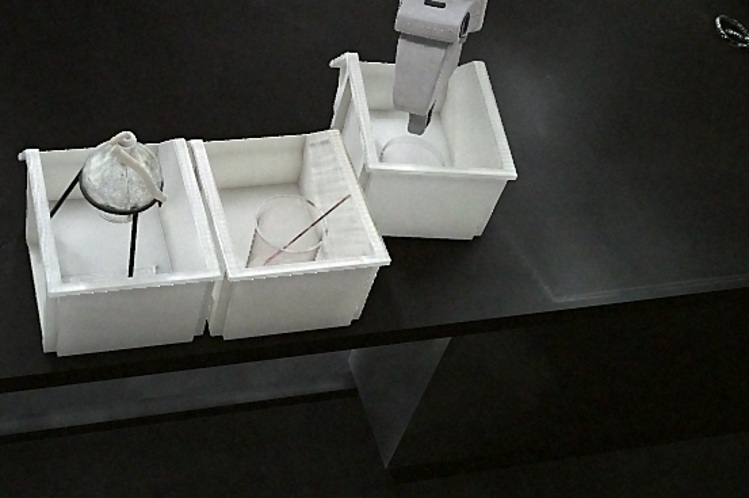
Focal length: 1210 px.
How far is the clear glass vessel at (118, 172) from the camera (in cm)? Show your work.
Physical span ≈ 7.3 cm
Endpoints: (82, 181), (159, 163)
Span in the image = √((159 - 82)² + (181 - 163)²) = 79 px
Depth = focal length × physical span / span in the image = 1210 × 7.3 / 79 = 111.8 cm
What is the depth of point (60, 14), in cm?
149.0
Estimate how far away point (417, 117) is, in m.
1.29
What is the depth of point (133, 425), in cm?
198.1
